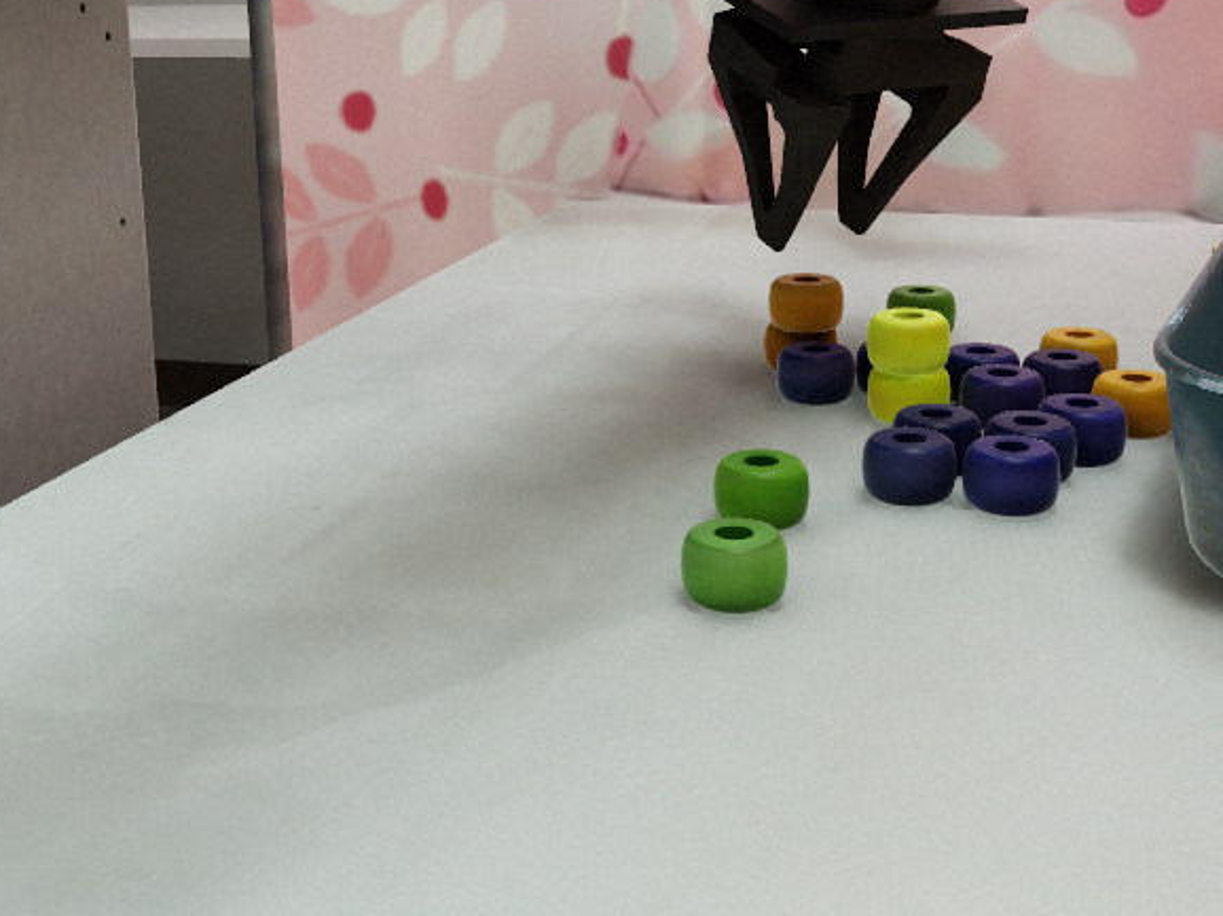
Input: Before I do anything, I need to know how wide the yellow bead near (906, 333) is. Use millimetres.
Output: 28 millimetres.
Input: How far is the yellow bead near (906, 333) from me, looking through this camera? Use millimetres.
Output: 616 millimetres.
Input: Quick check: width of the purple bead near (993, 479)? Use millimetres.
Output: 28 millimetres.
Input: Could you estimate how far the green bead near (745, 472) is from the camera? Use millimetres.
Output: 526 millimetres.
Input: How far are the green bead near (745, 472) and the purple bead near (993, 479) from each other? Use millimetres.
Output: 75 millimetres.
